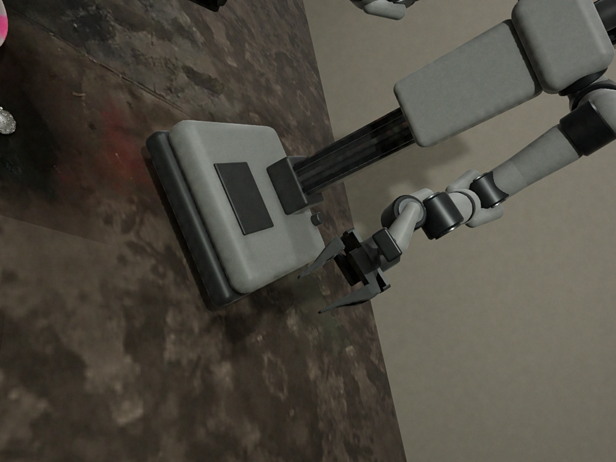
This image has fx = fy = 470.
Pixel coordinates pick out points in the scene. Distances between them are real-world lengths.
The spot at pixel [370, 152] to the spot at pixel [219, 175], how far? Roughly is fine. 0.4 m
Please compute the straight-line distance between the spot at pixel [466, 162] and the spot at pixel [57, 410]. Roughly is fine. 1.8 m
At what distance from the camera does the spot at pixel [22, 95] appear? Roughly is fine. 1.0 m
